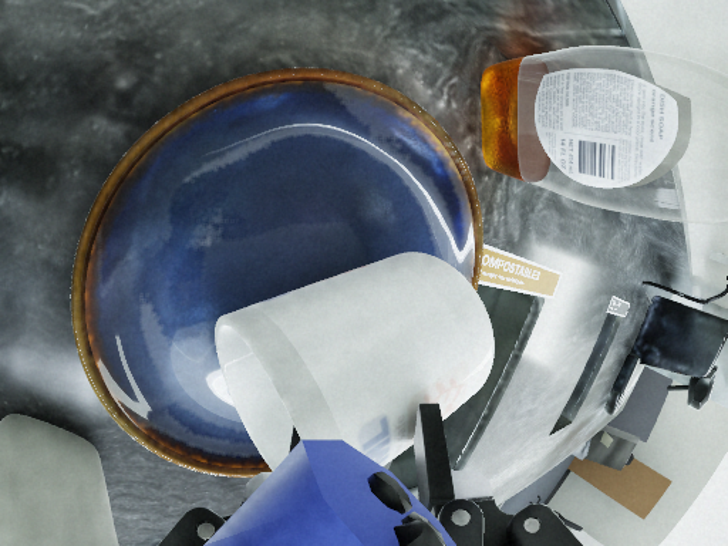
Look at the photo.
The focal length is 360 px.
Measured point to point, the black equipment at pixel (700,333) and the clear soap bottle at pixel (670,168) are 972 mm apart.
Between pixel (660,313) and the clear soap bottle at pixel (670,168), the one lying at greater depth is pixel (660,313).
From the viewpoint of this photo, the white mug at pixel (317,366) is 102 mm away.
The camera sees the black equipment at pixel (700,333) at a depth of 670 mm.
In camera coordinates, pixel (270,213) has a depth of 158 mm.
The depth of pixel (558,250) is 341 mm.
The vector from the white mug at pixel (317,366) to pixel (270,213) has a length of 83 mm.
